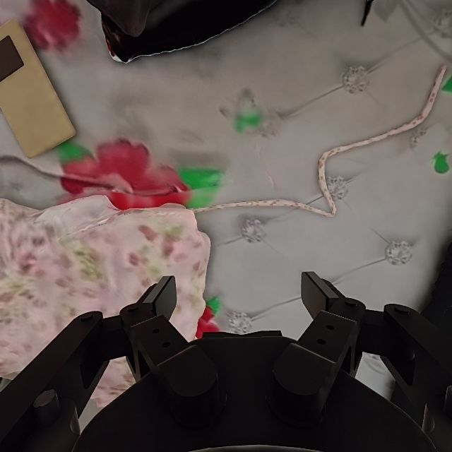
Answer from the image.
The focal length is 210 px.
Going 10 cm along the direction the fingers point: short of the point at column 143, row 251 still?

No

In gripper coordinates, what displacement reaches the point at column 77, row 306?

Left 17.9 cm, down 6.5 cm, forward 7.4 cm

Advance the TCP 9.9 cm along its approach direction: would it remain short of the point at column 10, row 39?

Yes

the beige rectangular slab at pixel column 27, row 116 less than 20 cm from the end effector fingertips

No

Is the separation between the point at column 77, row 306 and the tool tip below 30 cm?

Yes

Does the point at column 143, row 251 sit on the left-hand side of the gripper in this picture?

Yes

